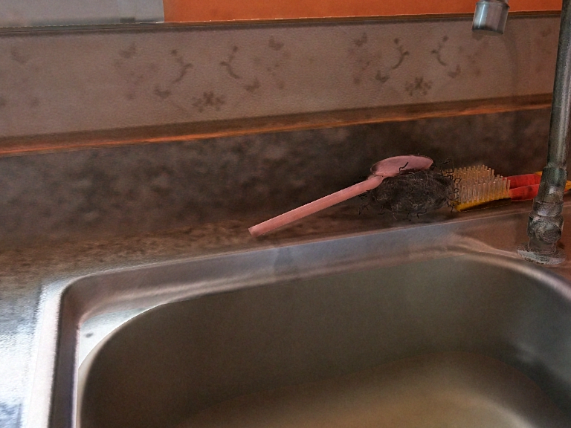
Q1. Depth reading at the pink spoon at x=386, y=168?
[A] 20.5 cm
[B] 34.6 cm
[C] 58.5 cm
[D] 12.1 cm
A1. C

Q2. How far away does the steel tap at x=549, y=195 sit from the point where this was shot?
[A] 100.3 cm
[B] 16.1 cm
[C] 54.5 cm
[D] 29.6 cm
A2. C

Q3. Looking at this photo, would you say the spot at x=565, y=64 is nearer to the camera than the spot at x=496, y=19?
[A] No
[B] Yes
A3. A

